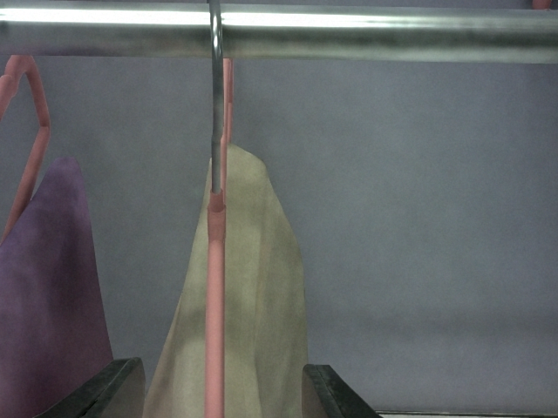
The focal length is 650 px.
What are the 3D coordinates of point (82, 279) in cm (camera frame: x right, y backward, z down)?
(-10.8, -35.4, 3.9)

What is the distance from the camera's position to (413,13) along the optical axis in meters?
0.189

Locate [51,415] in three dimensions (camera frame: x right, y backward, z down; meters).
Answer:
(-0.036, -0.103, 0.033)

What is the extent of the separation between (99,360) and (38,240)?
87 millimetres

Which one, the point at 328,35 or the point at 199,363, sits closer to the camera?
the point at 328,35

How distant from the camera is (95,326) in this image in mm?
364

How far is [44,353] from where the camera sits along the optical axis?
12.37 inches

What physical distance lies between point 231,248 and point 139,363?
175 mm

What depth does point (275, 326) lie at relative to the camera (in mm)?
381

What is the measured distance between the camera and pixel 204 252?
0.302 meters

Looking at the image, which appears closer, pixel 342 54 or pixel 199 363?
pixel 342 54

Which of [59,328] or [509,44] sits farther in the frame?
[59,328]

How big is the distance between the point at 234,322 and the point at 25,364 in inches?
3.93

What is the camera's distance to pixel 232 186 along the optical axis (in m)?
0.340

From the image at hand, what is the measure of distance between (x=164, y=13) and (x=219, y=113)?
0.108ft

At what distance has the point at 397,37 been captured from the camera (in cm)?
18.8

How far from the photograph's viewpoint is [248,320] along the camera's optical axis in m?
0.298
